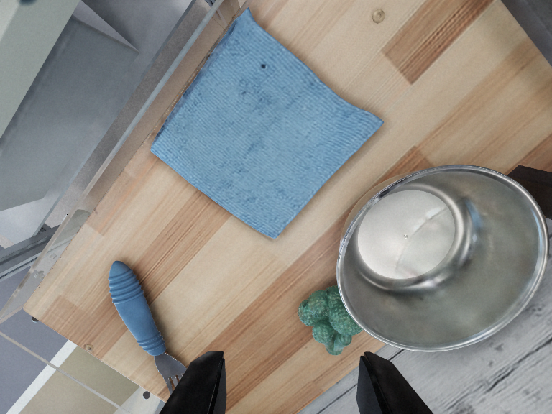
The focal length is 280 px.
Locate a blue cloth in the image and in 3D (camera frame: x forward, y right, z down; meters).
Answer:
[275,129], at (0.181, 0.000, -0.051)

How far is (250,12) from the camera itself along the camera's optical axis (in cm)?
16.4

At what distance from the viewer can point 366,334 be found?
233 millimetres

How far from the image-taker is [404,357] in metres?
0.213

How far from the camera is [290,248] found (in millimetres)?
212

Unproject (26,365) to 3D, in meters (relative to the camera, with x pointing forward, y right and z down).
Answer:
(0.921, -0.828, 0.527)

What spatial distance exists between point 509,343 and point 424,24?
20.0cm

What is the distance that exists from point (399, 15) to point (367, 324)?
19.1 cm

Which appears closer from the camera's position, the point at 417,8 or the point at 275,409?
the point at 417,8

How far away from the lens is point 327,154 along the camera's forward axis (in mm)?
185

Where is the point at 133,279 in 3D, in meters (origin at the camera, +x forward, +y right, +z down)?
(0.212, -0.109, 0.055)

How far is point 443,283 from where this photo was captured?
21.0cm

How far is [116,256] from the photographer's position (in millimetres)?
218

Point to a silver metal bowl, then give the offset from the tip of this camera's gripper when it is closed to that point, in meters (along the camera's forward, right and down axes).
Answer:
(430, 238), offset (0.096, 0.109, -0.044)

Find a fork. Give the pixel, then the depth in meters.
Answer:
(170,366), 0.242 meters

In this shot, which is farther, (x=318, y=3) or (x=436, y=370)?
(x=436, y=370)

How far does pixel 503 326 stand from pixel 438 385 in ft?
0.184

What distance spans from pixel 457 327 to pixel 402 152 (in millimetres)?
122

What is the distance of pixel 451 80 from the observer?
0.178 meters

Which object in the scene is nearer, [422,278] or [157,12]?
[422,278]
